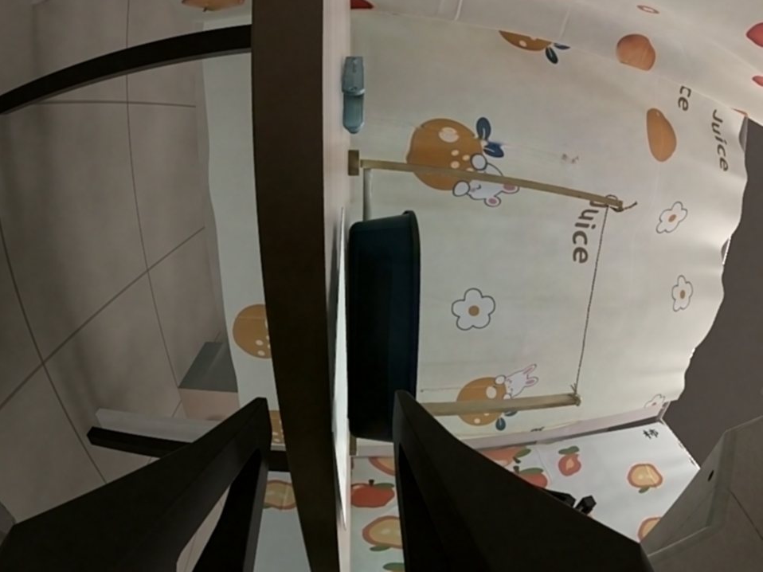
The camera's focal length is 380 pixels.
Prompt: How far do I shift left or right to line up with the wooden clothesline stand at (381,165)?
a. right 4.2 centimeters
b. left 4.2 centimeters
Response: a. right 4.2 centimeters

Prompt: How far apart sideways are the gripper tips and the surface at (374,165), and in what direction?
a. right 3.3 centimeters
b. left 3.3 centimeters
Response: a. right 3.3 centimeters

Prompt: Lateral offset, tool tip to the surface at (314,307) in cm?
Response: left 0.5 centimeters

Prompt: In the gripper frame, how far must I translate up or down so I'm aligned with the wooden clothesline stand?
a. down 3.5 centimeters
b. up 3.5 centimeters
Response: b. up 3.5 centimeters

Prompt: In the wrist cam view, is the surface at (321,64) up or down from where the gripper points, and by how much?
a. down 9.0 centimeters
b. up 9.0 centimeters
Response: b. up 9.0 centimeters

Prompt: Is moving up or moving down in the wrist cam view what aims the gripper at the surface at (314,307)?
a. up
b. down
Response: a. up

